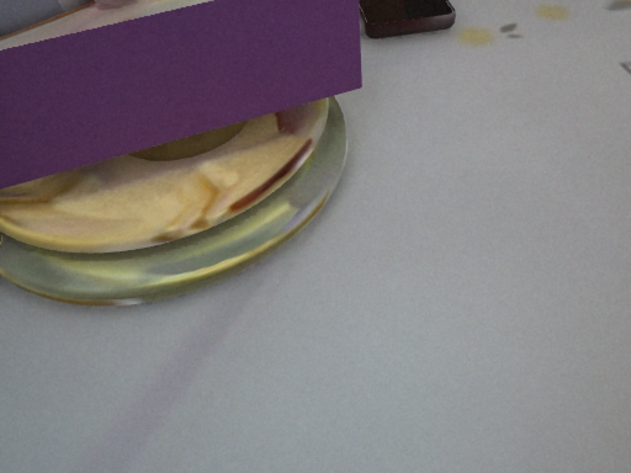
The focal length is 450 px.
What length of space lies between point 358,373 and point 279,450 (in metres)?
0.044

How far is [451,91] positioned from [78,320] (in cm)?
27.8

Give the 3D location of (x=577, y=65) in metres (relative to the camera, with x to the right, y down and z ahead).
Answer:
(0.192, -0.125, 0.330)

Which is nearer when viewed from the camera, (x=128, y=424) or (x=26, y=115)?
(x=128, y=424)

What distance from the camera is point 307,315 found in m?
0.214

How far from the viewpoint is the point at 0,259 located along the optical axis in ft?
0.793

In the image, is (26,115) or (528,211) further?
(528,211)

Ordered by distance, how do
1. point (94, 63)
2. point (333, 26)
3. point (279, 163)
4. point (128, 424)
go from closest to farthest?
1. point (128, 424)
2. point (94, 63)
3. point (333, 26)
4. point (279, 163)

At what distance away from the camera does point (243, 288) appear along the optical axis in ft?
0.744

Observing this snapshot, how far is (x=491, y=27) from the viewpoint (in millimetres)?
378

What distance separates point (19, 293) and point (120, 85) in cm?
12.1

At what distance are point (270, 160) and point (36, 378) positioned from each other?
6.44 inches

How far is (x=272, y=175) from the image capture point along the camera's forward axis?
0.256 metres

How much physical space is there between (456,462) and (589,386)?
0.211 feet

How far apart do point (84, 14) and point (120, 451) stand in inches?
7.91

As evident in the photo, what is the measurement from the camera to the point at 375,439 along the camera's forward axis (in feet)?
0.576

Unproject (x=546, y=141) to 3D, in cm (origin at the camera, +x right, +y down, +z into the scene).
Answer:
(14.4, -5.9, 28.0)

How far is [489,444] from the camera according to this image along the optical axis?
0.171 meters

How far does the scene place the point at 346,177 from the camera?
0.273 meters

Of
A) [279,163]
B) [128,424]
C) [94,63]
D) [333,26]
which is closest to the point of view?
[128,424]

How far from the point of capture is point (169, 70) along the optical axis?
226mm

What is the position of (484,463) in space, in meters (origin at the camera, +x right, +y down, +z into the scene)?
(0.063, 0.084, 0.167)
